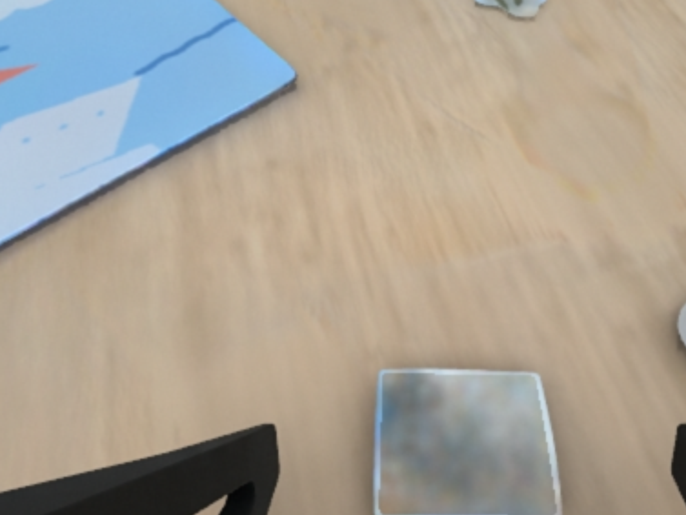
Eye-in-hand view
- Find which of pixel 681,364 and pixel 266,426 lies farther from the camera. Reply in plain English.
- Pixel 681,364 is further away.
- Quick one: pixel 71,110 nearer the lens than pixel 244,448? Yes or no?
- No
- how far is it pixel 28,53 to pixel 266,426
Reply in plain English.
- approx 31.3 centimeters
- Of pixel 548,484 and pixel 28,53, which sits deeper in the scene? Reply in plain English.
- Pixel 28,53 is further.
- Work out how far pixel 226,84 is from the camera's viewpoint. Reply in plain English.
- Approximately 28.0 centimeters.
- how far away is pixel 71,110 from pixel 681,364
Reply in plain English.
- Estimated: 33.7 centimeters.
